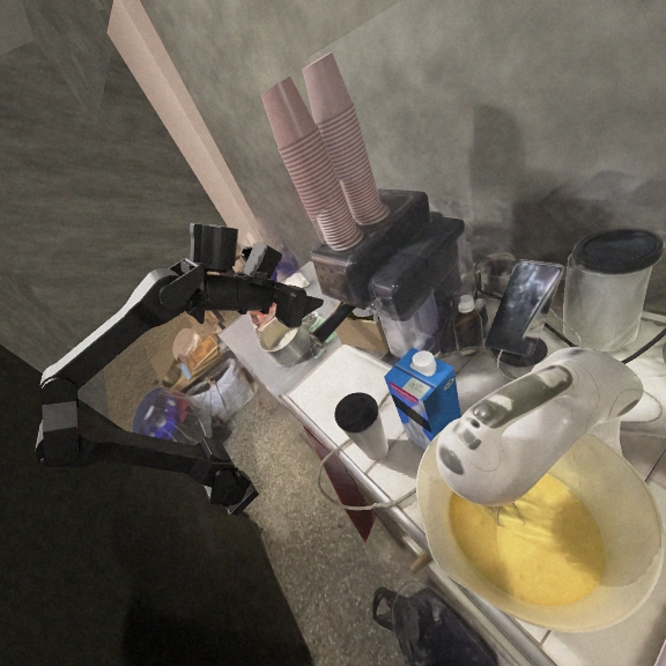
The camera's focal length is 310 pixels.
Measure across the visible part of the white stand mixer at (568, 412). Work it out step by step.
Physical size ≈ 22.9 cm
Opposite edges: (458, 494), (629, 368)
Size in the image = √((629 − 458)² + (494 − 368)²) = 212 px
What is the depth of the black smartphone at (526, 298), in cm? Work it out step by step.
Physical size ≈ 17.7 cm
Opposite edges: (507, 352), (540, 261)
Size in the image = √((540 − 507)² + (352 − 261)²) = 97 px
Depth = focal length × physical size / size in the image = 310 × 17.7 / 97 = 56.6 cm
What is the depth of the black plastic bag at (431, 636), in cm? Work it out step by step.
Physical size ≈ 23.6 cm
Opposite edges: (406, 660), (459, 611)
Size in the image = √((459 − 406)² + (660 − 611)²) = 72 px
Depth = focal length × physical size / size in the image = 310 × 23.6 / 72 = 101.6 cm
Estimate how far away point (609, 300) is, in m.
0.51
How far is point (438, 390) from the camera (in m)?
0.46
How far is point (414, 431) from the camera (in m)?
0.56
